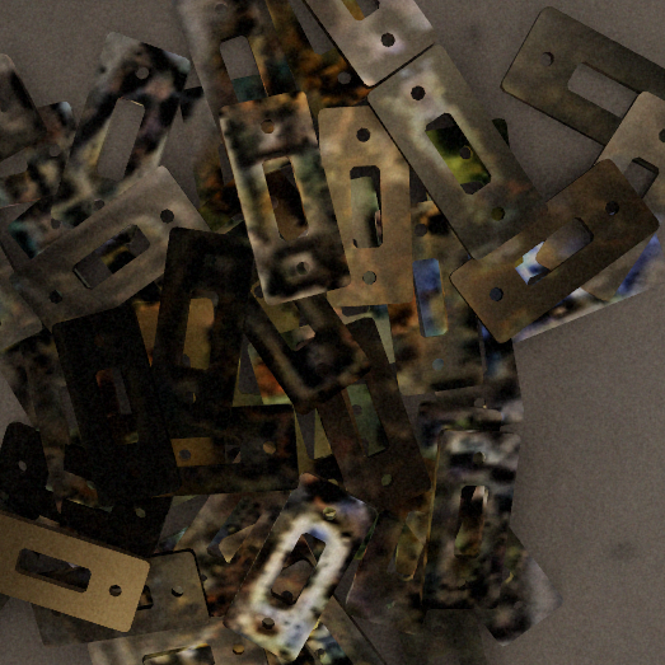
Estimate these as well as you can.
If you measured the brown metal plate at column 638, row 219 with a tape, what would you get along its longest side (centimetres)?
4.6

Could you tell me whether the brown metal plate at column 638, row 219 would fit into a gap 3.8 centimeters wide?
Yes.

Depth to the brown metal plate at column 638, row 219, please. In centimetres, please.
15.1

